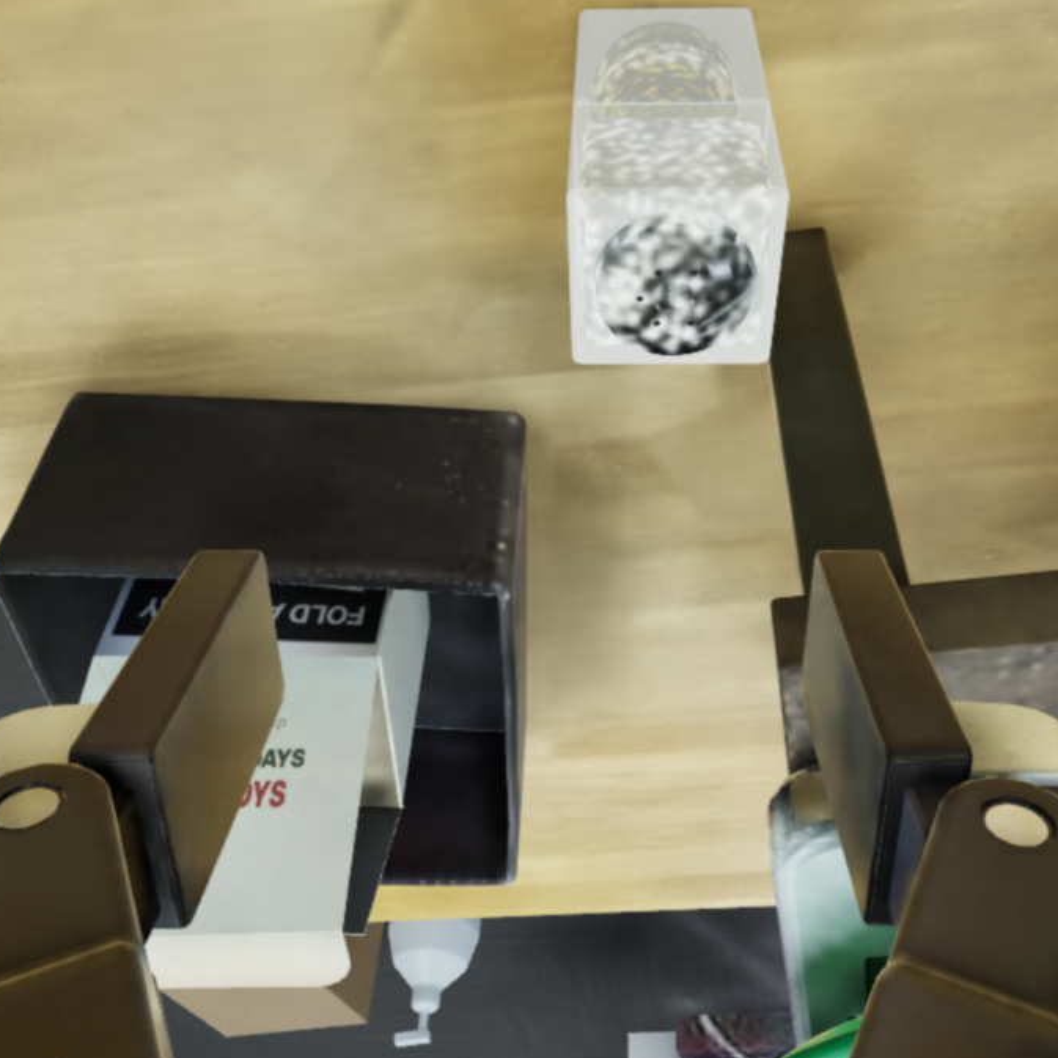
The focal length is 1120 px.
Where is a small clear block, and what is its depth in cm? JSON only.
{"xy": [642, 126], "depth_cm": 20.4}
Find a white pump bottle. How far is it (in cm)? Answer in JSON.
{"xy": [428, 947], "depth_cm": 175.9}
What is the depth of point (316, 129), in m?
0.27
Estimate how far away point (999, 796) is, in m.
0.09
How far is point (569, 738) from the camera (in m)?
0.45
